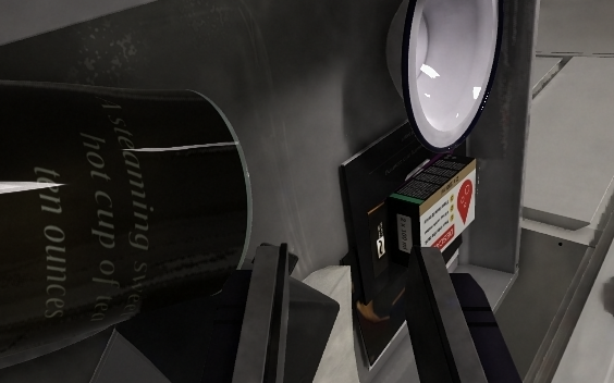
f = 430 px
Input: What's the depth to the flat black box at pixel (x=363, y=181)? In metres, please. Digits only.
Output: 0.355
Input: Check which of the white bowl at pixel (x=431, y=26) and the spot at pixel (x=197, y=281) is farther from the camera.
Output: white bowl at pixel (x=431, y=26)
Input: Which is at less depth: the spot at pixel (x=169, y=351) or the spot at pixel (x=402, y=50)?
Output: spot at pixel (x=169, y=351)
Input: am i right that the spot at pixel (x=71, y=210) is further from camera than the spot at pixel (x=177, y=221)
Output: No.
